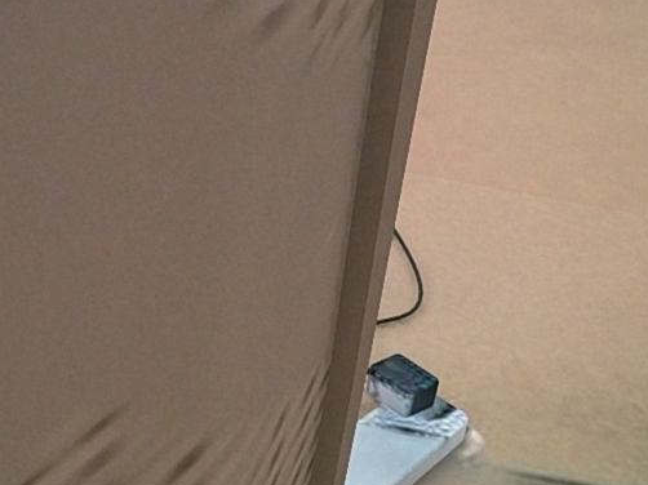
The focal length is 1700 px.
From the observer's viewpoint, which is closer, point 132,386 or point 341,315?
point 132,386

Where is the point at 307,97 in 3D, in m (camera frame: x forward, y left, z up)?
(0.475, 0.005, 0.040)

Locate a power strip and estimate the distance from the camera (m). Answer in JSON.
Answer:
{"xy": [395, 423], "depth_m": 1.503}

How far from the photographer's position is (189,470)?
49.8 centimetres

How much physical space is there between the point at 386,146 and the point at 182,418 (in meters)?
0.145

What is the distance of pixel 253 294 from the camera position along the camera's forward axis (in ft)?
1.596

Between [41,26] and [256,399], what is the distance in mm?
219

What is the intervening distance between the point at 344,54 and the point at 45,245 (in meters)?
0.157

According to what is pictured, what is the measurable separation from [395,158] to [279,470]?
0.121m

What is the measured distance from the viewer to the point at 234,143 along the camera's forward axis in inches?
16.86

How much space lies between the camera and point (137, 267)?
0.414 meters

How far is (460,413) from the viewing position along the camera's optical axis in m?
1.523

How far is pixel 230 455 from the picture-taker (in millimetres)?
527

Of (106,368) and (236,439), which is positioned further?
(236,439)

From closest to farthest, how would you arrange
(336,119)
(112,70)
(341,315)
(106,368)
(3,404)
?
(112,70) < (3,404) < (106,368) < (336,119) < (341,315)

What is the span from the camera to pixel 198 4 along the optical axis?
15.00 inches

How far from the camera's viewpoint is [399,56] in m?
0.554

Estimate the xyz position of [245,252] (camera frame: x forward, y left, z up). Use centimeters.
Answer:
(46.7, 2.1, -0.3)
